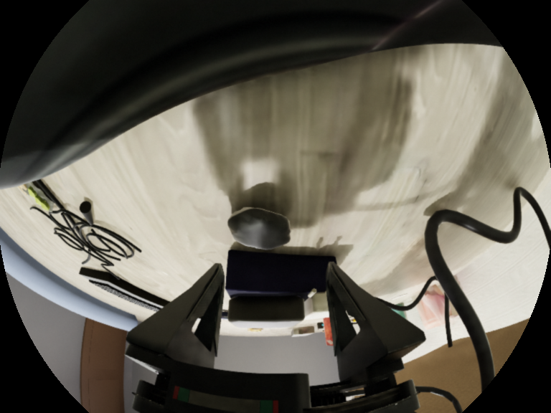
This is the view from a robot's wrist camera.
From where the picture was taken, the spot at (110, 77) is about 2.4 centimetres away.
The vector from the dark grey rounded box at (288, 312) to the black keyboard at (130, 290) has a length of 39.3 centimetres.
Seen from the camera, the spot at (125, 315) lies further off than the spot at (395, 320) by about 100.7 centimetres.
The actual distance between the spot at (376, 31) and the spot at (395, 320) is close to 10.7 centimetres.
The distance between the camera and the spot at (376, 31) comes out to 3.5 centimetres.
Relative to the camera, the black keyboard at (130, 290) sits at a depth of 32.7 centimetres.
